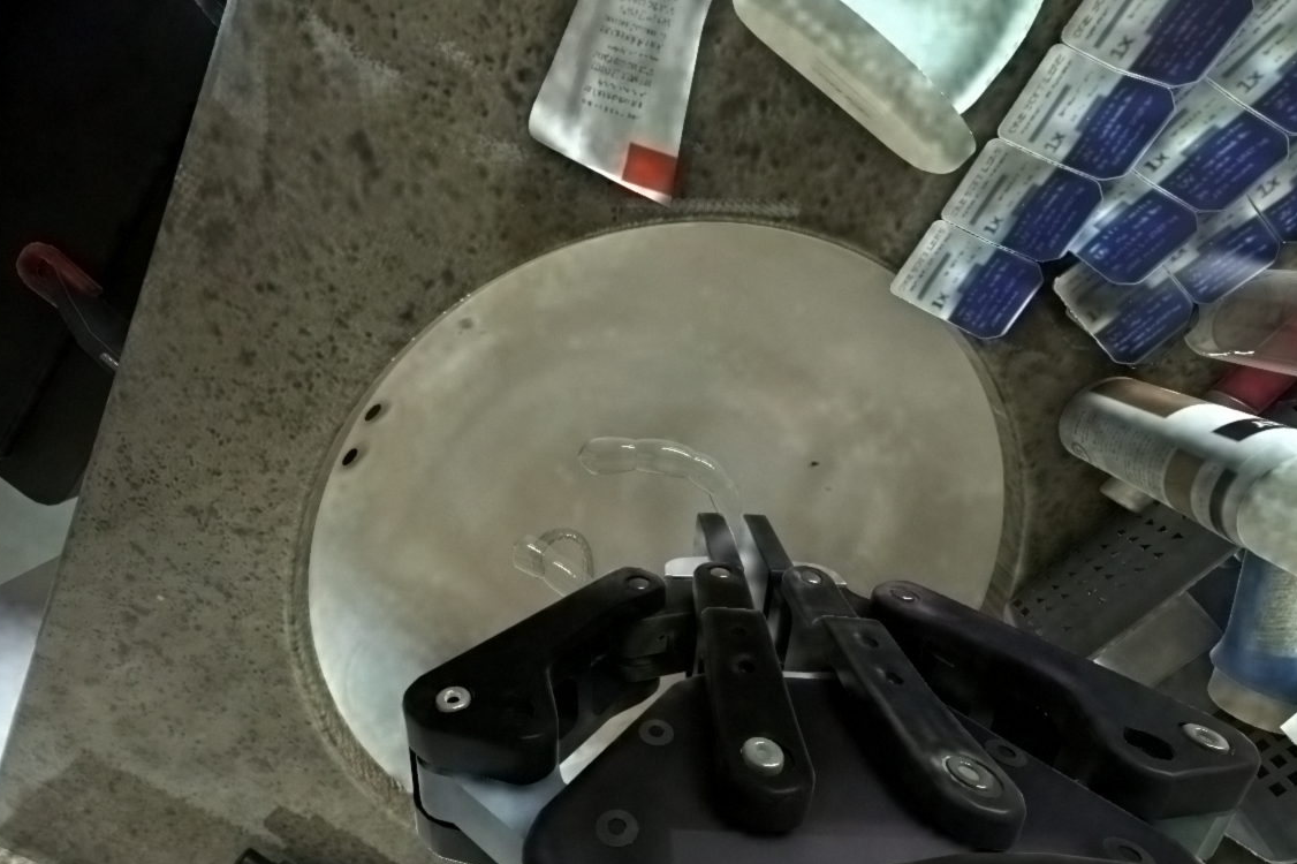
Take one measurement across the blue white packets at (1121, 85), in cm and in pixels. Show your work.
Physical size ≈ 4.4 cm
Edge pixels: (1058, 43), (1171, 119)
Size in pixels = √((1171 − 1058)² + (119 − 43)²) = 136 px
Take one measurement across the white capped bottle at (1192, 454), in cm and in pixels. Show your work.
Physical size ≈ 3.7 cm
Edge pixels: (1174, 509), (1210, 402)
Size in pixels = √((1210 − 1174)² + (509 − 402)²) = 113 px
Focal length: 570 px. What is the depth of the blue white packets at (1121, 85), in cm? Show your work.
Distance = focal length × physical size ÷ size in pixels = 570 × 4.4 ÷ 136 = 18.4 cm
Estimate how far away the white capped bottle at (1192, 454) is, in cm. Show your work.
Distance = focal length × physical size ÷ size in pixels = 570 × 3.7 ÷ 113 = 18.7 cm
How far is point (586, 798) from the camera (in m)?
0.072
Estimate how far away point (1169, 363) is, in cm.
22.5
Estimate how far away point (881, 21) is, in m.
0.188
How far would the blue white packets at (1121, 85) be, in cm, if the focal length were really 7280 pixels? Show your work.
Distance = focal length × physical size ÷ size in pixels = 7280 × 4.4 ÷ 136 = 235.5 cm
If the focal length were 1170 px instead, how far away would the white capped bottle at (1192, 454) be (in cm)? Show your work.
Distance = focal length × physical size ÷ size in pixels = 1170 × 3.7 ÷ 113 = 38.3 cm
